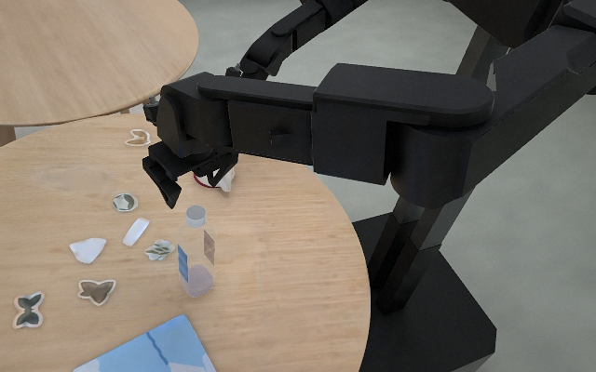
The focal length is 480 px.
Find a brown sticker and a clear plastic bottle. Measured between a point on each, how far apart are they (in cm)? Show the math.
Brown sticker: at (93, 288), depth ≈ 88.0 cm
Clear plastic bottle: at (193, 276), depth ≈ 84.1 cm
Offset across the image ≈ 19.3 cm
Depth offset = 88.0 - 84.1 = 3.9 cm
Straight-line distance = √(offset across the image² + depth offset²) = √(19.3² + 3.9²) = 19.7 cm
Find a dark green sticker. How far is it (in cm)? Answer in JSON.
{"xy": [27, 303], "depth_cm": 84.2}
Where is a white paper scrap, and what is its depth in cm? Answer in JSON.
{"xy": [92, 245], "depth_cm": 94.3}
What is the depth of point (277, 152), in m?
0.537
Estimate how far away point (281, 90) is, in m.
0.523
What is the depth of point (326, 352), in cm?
86.4
